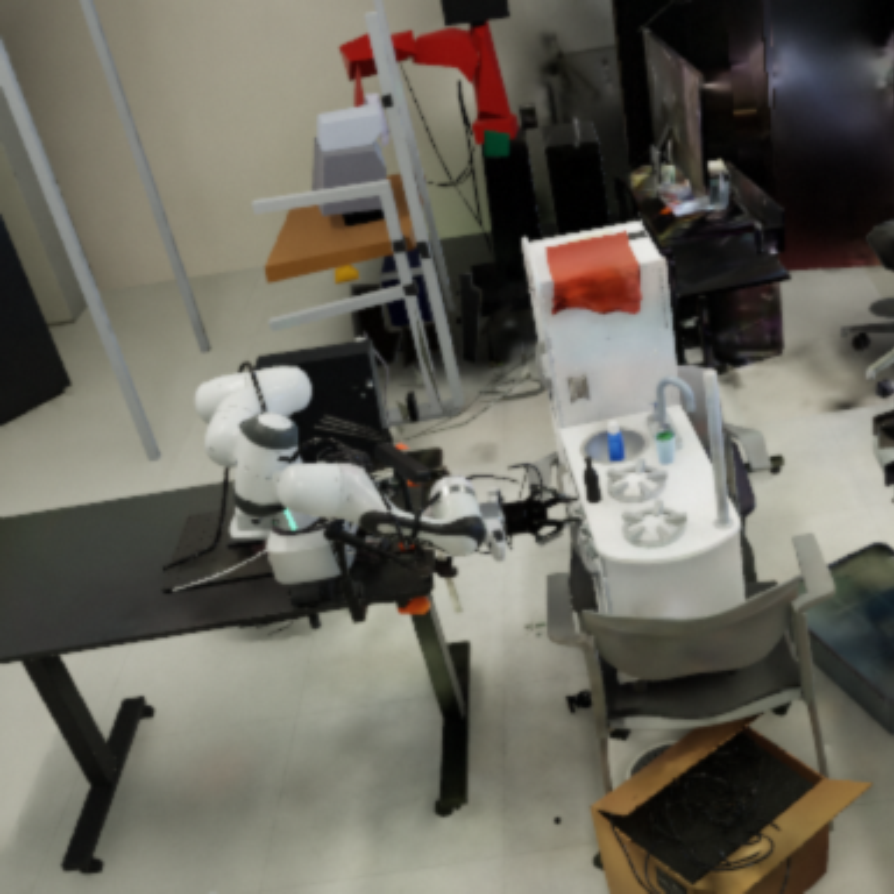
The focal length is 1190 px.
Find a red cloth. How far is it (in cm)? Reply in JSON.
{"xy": [585, 266], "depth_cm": 269.7}
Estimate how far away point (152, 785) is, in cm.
326.9
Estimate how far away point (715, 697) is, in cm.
265.4
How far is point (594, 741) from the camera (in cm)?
318.7
